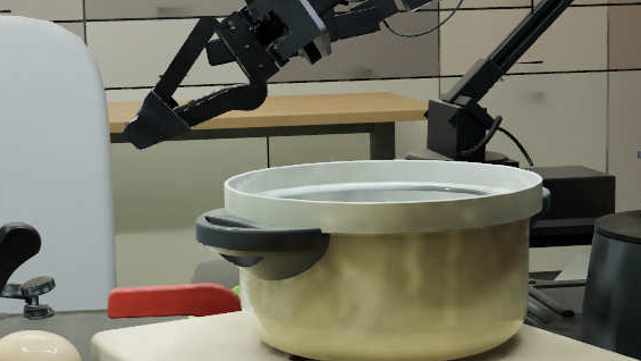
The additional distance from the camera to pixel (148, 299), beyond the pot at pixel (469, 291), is 30.9cm.
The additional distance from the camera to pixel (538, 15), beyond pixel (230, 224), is 80.7cm.
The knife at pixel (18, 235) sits 47.2cm from the camera.
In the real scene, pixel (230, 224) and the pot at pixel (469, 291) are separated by 8.4cm, point to point.
